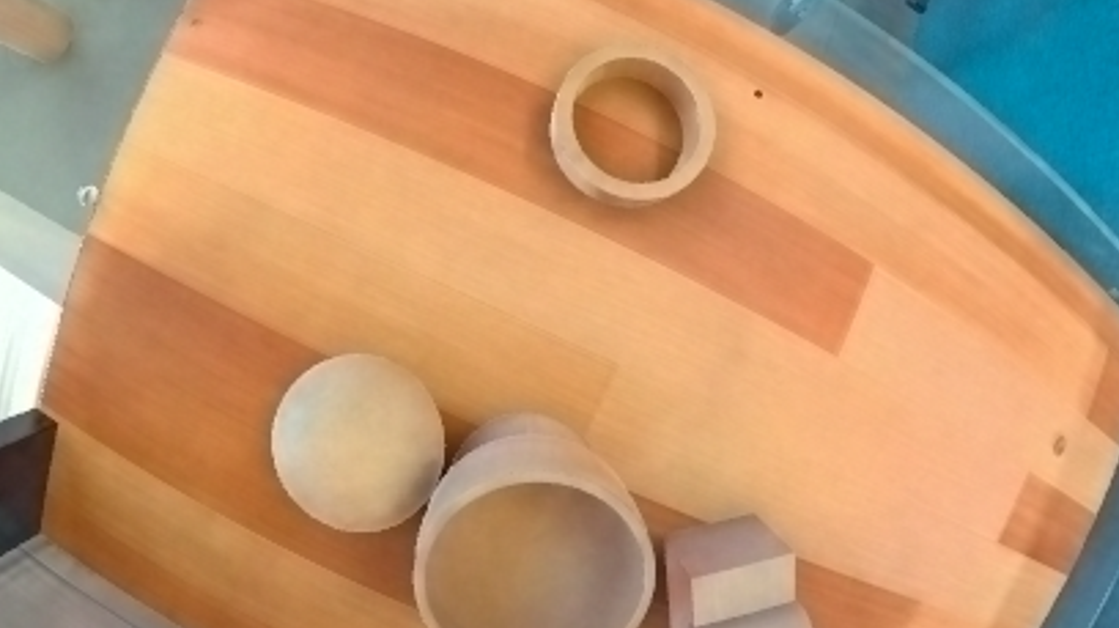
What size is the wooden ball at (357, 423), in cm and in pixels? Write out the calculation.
Actual span: about 4.0 cm
Opposite edges: (357, 354), (357, 531)
Span in pixels = 531 - 354 = 177 px
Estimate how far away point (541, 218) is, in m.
0.160
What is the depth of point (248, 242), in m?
0.160
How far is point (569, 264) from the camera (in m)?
0.161
